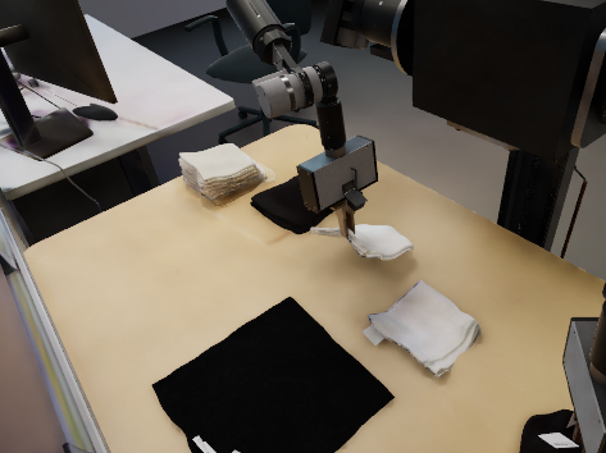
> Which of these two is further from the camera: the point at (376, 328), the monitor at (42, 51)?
The monitor at (42, 51).
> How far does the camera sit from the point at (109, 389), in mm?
884 mm.
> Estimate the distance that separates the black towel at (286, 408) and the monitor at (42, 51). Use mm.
1298 mm.
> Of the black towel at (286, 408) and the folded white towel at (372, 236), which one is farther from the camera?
The folded white towel.
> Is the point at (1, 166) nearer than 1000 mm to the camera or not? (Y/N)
N.
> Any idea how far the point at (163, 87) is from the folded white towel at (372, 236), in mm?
1160 mm.
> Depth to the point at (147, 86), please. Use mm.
1835 mm.
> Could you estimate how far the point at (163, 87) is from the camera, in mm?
1808 mm.
